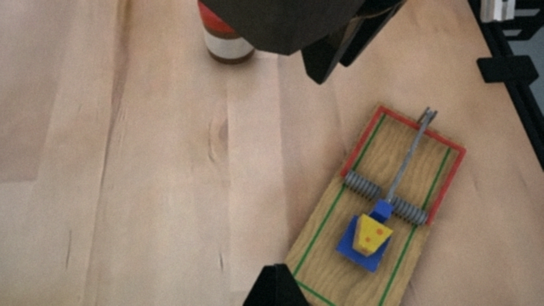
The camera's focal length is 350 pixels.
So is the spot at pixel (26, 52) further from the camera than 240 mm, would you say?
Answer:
yes
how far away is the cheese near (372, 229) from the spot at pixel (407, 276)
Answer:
It comes to 47 mm.
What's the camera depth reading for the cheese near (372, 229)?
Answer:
I'd say 208 mm.
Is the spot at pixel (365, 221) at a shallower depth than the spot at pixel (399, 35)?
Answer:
yes
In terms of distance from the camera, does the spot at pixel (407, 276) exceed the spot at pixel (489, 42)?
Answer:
no
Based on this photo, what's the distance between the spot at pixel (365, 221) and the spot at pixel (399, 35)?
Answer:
Around 204 mm.
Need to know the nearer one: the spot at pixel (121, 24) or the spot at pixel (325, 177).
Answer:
The closer one is the spot at pixel (325, 177).
